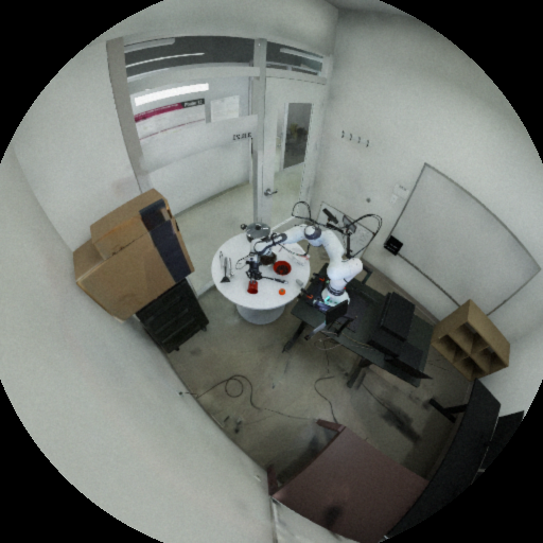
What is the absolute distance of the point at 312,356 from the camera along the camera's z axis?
202.8 centimetres

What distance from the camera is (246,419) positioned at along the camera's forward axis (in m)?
1.60

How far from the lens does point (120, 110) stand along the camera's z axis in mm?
641

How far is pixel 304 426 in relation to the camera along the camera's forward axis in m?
1.56

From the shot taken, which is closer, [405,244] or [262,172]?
[262,172]

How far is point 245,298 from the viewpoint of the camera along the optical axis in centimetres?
161.4

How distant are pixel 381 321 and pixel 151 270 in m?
1.66

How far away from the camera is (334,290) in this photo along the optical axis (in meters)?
1.32

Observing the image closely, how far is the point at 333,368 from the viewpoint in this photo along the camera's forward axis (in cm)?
194.6

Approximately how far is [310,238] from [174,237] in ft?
2.89

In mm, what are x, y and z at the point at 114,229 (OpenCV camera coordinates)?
(-825, -220, 814)

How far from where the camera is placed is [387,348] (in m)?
1.18

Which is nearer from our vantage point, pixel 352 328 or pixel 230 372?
pixel 352 328

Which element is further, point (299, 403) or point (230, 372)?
point (230, 372)

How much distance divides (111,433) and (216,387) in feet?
5.15

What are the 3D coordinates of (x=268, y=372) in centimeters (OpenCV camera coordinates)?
(-2.8, 105.2, 191.1)

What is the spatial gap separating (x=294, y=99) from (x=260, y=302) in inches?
76.61
